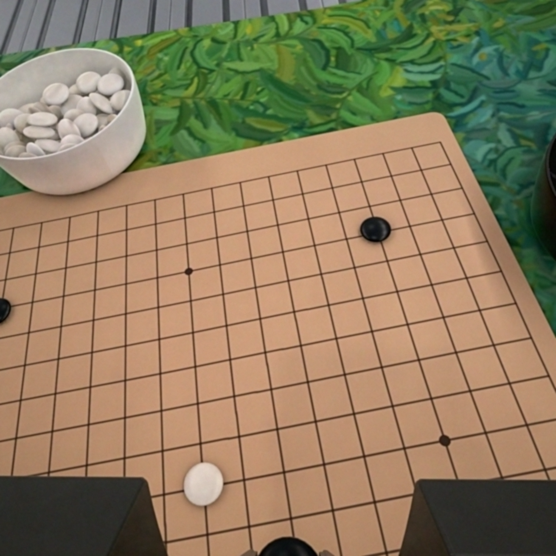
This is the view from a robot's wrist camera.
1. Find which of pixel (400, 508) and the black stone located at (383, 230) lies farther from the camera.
The black stone located at (383, 230) is more distant.
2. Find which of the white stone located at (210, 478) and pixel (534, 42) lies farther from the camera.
Pixel (534, 42) is more distant.
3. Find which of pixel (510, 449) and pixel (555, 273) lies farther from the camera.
Pixel (555, 273) is more distant.
